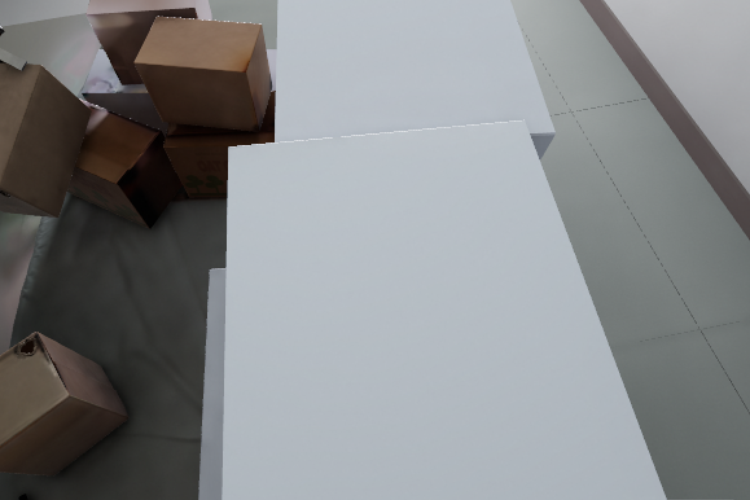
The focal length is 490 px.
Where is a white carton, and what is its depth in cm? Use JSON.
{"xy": [492, 389], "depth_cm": 36.8}
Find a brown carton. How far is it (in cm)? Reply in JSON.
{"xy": [223, 91], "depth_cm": 80.6}
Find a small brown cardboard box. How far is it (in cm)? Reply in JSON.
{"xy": [58, 386], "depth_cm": 64.3}
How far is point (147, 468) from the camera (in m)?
0.779
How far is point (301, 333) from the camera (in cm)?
39.6
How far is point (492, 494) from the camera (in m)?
0.334
